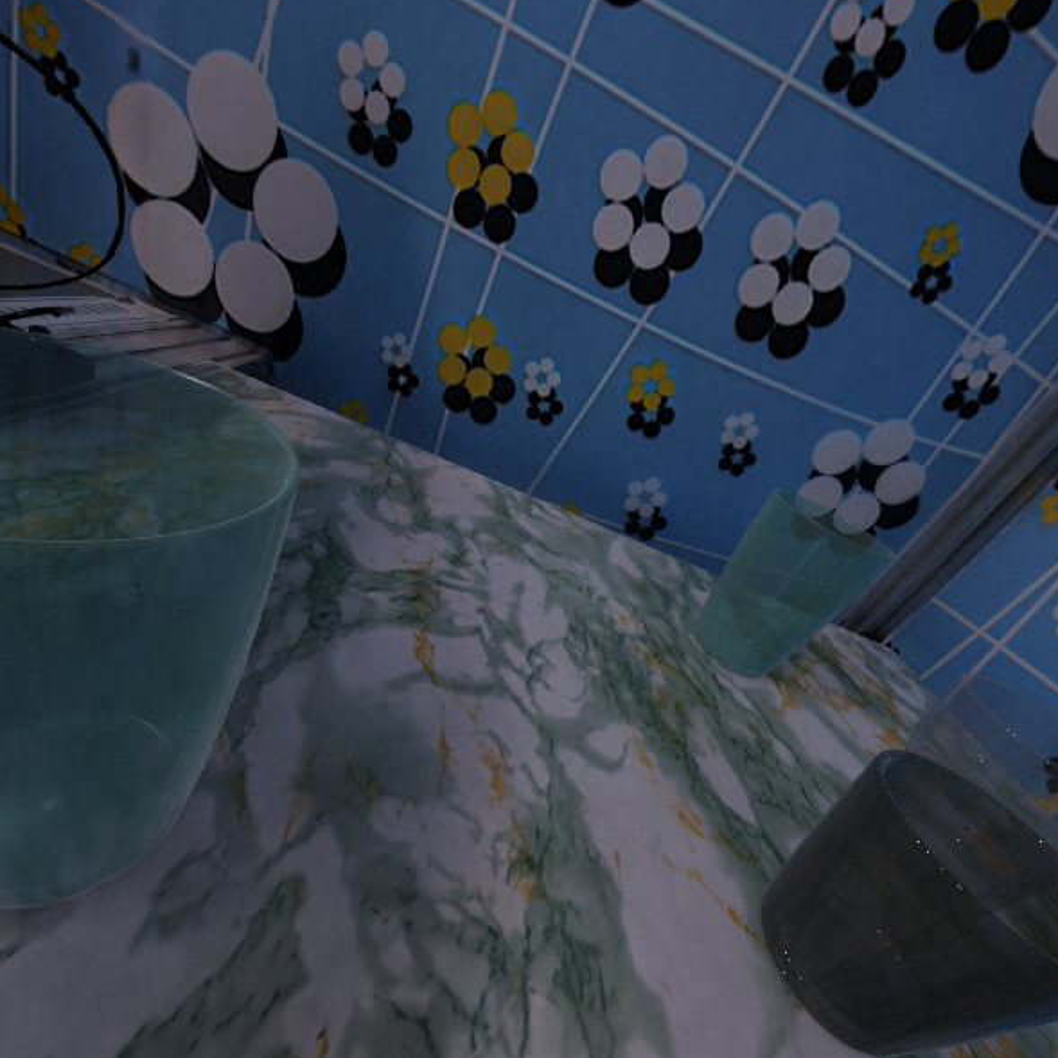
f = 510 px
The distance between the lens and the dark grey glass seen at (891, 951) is 5.9 in.
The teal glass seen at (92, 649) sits 3.0 in from the camera.
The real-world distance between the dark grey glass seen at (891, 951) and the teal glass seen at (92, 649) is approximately 8.5 in.
